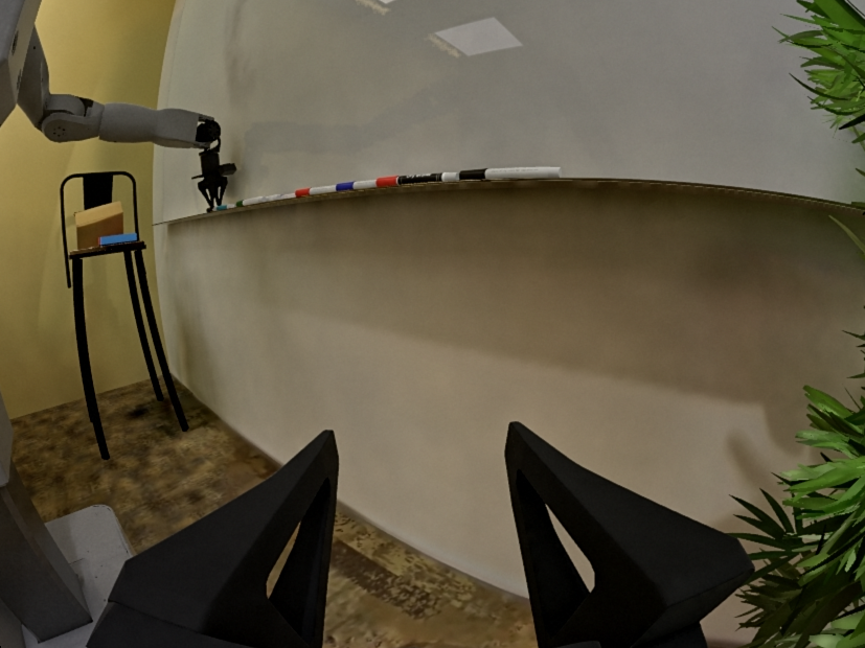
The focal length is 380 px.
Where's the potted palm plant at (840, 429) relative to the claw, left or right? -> right
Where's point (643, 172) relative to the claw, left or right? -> right
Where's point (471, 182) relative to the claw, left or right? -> right
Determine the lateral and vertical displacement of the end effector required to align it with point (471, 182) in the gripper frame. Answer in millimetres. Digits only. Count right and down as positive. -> (73, -39)
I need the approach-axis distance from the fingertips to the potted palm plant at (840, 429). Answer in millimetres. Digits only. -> 19
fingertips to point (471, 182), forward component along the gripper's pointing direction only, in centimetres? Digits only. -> 41.7
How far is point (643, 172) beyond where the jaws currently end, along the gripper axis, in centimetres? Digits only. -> 33.7
